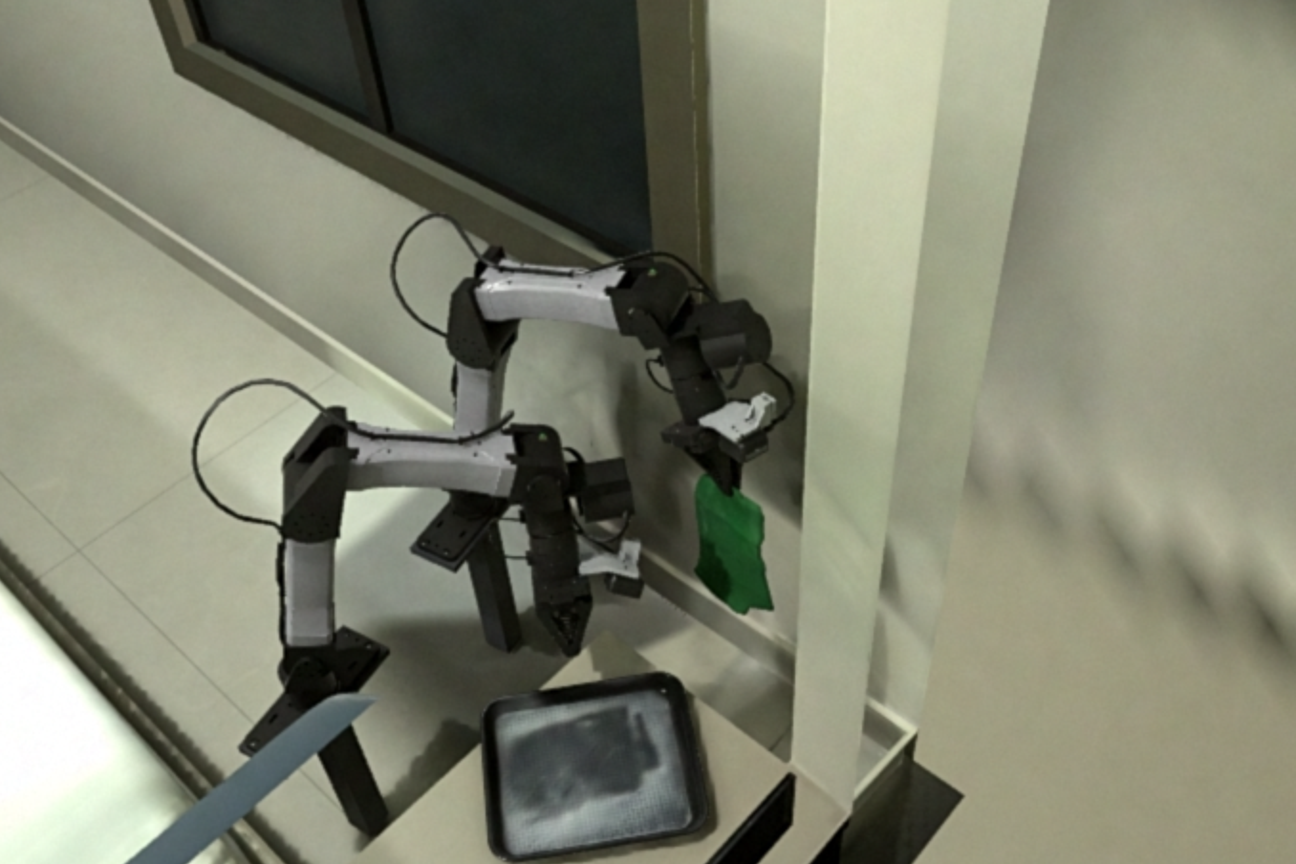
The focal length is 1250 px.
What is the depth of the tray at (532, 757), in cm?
144.1
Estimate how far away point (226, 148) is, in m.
2.360
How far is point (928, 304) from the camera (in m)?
1.307
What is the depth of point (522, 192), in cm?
176.6
